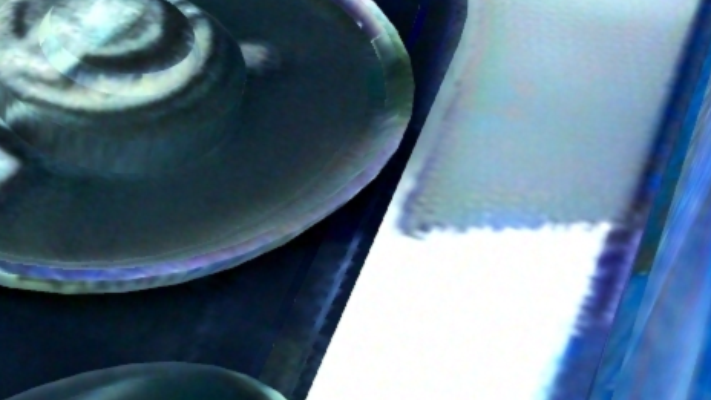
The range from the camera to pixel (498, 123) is 22.2 cm.
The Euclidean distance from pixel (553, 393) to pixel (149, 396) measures 6.1 cm.
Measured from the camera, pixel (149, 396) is 14.8 cm away.
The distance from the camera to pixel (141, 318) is 18.7 cm.
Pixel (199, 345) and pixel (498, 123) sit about 6.6 cm from each other.
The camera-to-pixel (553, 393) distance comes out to 18.4 cm.
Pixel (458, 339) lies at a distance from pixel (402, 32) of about 6.7 cm.
